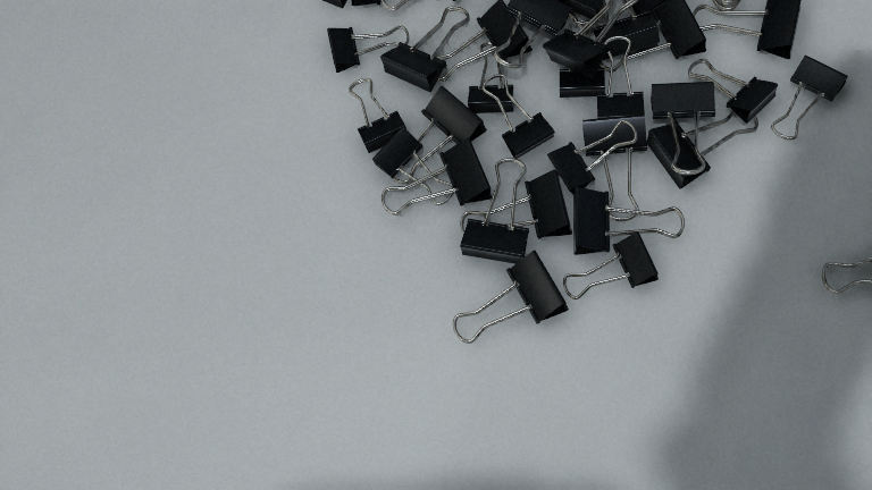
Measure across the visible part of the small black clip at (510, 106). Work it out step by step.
Actual size ~ 3.6 cm
Edges: (492, 75), (535, 147)
Size in pixels = sqrt((535 - 492)**2 + (147 - 75)**2) = 84 px
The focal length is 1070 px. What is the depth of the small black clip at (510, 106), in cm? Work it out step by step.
Distance from the camera = focal length * actual size / size in pixels = 1070 * 3.6 / 84 = 45.9 cm
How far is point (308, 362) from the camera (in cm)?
42.4
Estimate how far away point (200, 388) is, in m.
0.426
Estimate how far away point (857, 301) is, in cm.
40.2
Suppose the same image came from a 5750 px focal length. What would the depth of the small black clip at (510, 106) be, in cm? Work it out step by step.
Distance from the camera = focal length * actual size / size in pixels = 5750 * 3.6 / 84 = 246.4 cm
